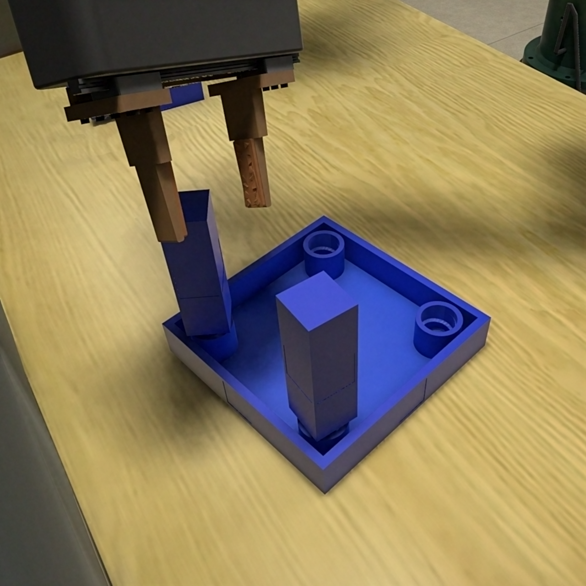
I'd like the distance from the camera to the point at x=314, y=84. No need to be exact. About 0.74 m
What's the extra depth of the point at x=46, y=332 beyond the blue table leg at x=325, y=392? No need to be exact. About 0.15 m
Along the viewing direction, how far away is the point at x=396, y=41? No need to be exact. About 0.79 m
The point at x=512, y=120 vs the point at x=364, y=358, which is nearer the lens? The point at x=364, y=358
